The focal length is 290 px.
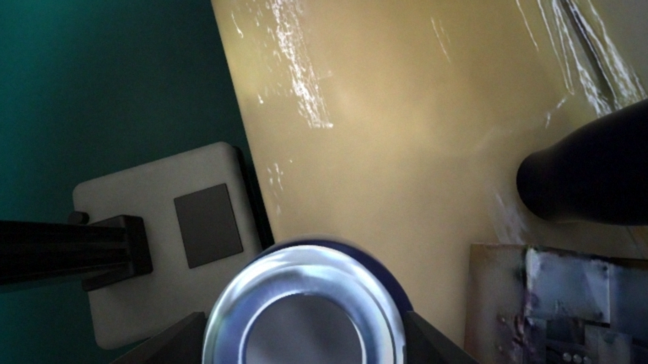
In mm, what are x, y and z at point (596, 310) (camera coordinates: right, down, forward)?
(169, 80, 181)

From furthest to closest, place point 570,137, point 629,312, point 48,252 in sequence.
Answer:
point 48,252, point 570,137, point 629,312

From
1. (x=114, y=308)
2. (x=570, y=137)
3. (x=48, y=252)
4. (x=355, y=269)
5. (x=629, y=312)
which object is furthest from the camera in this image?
(x=114, y=308)

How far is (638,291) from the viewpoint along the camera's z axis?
0.167m

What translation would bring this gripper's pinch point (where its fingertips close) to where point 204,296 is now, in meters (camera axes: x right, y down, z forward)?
(-0.309, 0.257, 0.681)

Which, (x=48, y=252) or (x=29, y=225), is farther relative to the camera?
(x=48, y=252)

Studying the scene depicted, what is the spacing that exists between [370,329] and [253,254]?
0.760 metres

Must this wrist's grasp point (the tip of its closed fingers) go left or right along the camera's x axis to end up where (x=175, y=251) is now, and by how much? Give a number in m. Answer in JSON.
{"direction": "left", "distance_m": 0.395}

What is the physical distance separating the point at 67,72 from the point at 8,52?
0.255m

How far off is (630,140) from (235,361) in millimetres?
236

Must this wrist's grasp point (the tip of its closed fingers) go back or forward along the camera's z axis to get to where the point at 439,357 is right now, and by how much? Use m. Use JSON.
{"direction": "back", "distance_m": 0.027}

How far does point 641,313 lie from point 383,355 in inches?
7.22

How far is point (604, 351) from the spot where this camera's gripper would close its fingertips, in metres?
0.189

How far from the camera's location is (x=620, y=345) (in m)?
0.166

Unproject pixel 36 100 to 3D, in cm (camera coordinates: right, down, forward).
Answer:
(-107.3, -30.4, 109.0)

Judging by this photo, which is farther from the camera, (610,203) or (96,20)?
(96,20)

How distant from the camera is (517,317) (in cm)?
19.2

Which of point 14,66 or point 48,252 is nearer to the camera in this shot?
point 48,252

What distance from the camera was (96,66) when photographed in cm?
111.7

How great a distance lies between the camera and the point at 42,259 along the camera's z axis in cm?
50.0

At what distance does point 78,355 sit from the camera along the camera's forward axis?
92.7cm

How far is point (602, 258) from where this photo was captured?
187mm

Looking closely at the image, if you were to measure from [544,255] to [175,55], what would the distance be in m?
1.298

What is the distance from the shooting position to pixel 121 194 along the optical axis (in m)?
0.818

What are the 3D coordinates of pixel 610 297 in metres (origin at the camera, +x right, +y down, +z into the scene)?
(0.179, 0.072, 0.182)

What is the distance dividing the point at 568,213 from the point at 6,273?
27.35 inches

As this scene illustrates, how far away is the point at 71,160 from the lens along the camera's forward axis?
104.7 cm
